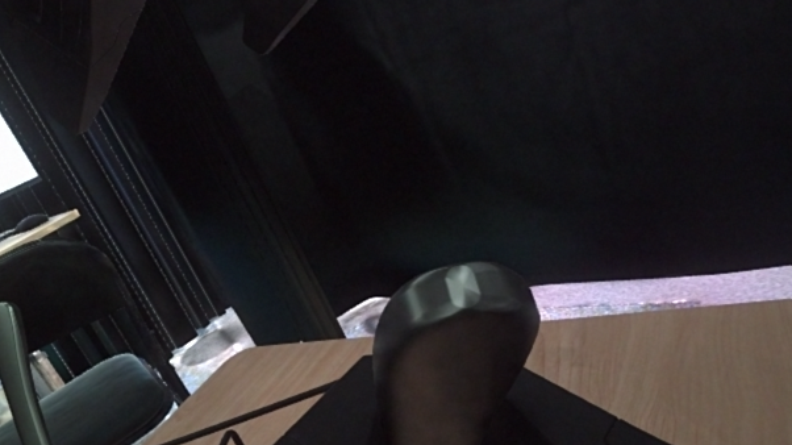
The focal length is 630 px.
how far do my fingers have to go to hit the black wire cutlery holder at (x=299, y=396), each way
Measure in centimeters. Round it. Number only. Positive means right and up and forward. -3, -7, 11
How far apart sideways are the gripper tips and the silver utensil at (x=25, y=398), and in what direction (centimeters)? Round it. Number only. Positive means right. -16
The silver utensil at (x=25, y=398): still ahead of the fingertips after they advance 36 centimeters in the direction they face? No.
